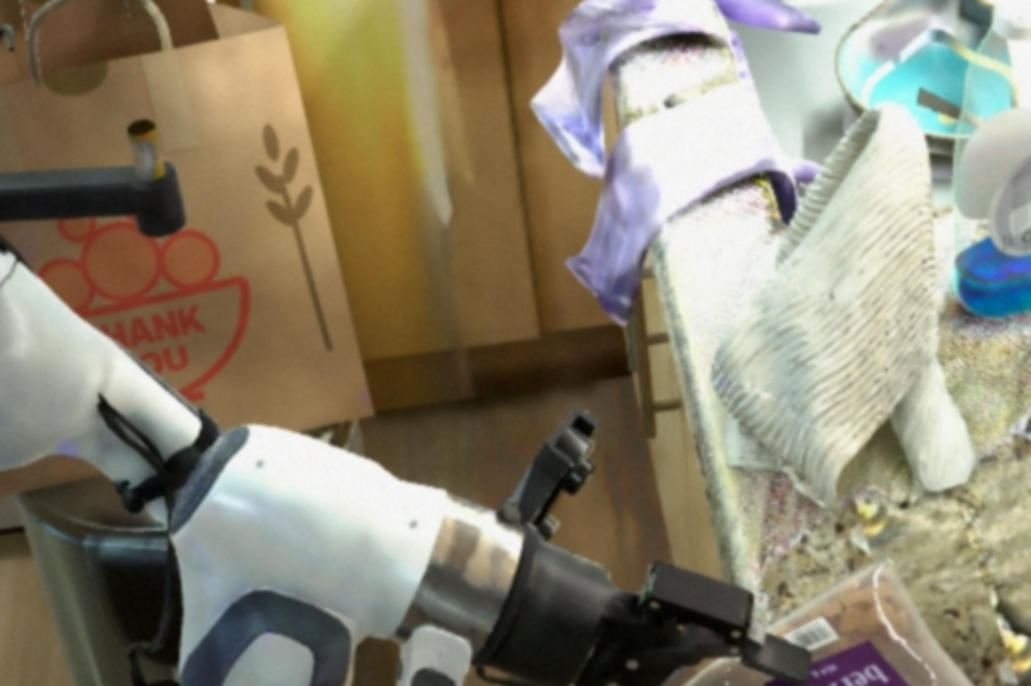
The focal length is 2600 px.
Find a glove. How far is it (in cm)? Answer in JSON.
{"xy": [573, 96], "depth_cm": 225.7}
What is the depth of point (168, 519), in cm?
148.7
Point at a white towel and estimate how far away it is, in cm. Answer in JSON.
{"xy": [782, 381], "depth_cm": 160.0}
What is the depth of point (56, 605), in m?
2.107
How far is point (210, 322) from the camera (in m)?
1.965
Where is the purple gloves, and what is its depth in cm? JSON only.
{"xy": [694, 140], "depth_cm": 192.1}
